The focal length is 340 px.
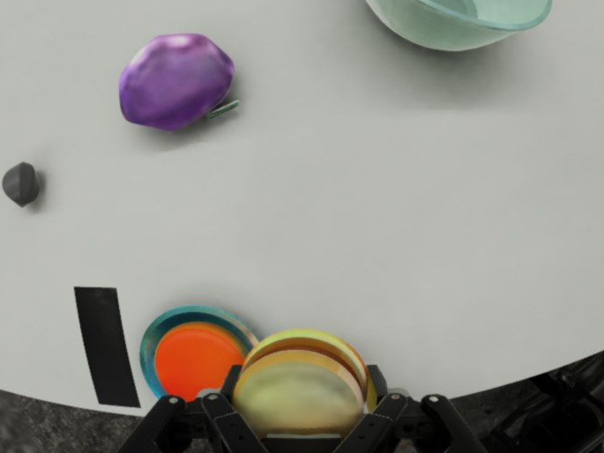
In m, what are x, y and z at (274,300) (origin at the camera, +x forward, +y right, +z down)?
(0.234, -0.020, 0.052)

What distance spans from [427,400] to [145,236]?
0.716 ft

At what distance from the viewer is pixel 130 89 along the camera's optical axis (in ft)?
0.598

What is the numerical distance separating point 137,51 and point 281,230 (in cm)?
20.3

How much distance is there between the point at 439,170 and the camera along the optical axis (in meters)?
0.235

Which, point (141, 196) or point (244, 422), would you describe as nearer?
point (244, 422)

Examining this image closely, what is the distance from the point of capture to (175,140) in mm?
239

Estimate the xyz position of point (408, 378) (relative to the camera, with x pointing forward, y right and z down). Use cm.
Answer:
(23.1, 8.2, 11.7)

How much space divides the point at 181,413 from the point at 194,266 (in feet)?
0.402

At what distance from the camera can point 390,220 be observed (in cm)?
23.4

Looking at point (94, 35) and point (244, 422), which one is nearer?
point (244, 422)

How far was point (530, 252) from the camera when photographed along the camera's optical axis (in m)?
0.232

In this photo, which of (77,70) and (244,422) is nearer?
(244,422)

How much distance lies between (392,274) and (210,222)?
13.7 cm

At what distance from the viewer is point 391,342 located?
0.761ft

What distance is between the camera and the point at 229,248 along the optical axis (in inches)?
9.28

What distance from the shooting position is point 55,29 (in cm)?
24.5

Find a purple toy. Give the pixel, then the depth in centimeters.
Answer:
[197, 77], 19.0 centimeters

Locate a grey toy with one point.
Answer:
(24,189)
